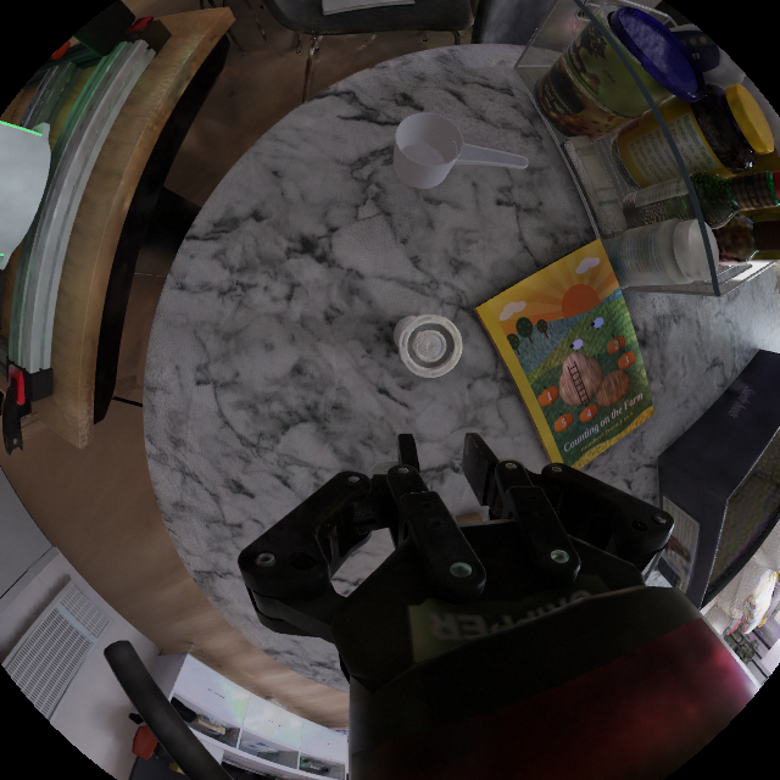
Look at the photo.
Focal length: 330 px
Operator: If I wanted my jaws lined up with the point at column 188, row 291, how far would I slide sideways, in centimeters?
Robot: Just about 19.2 cm to the left.
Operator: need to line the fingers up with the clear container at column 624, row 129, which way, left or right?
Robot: Right, I think.
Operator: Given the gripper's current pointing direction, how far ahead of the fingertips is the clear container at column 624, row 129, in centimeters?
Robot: It's 1.8 cm.
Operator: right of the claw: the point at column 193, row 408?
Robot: No
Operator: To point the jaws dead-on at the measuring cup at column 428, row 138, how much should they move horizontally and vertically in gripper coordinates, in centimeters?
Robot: The in-plane displacement from the gripper axis to the measuring cup at column 428, row 138 amounts to 1.0 cm to the right and 21.3 cm up.
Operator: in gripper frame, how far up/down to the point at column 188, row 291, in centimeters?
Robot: For the arm to point straight at the point at column 188, row 291, its up/down shift in the gripper frame is 9.4 cm up.
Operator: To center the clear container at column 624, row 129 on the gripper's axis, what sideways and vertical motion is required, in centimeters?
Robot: You'd move 14.1 cm to the right and 21.5 cm up.
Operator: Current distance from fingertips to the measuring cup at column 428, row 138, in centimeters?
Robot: roughly 23.3 cm
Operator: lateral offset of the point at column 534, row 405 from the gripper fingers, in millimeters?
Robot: That's 104 mm to the right.
